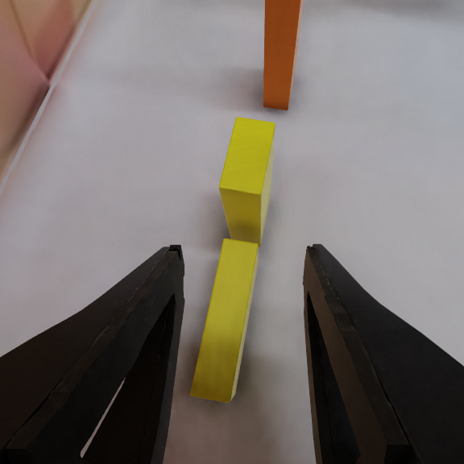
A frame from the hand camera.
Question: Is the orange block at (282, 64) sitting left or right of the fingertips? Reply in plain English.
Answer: I'm going with right.

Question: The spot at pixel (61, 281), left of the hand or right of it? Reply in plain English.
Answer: Left.

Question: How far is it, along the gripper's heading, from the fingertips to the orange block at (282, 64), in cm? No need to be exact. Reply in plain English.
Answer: About 11 centimetres, forward only.

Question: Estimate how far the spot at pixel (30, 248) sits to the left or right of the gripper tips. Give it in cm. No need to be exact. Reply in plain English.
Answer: About 11 centimetres to the left, I think.

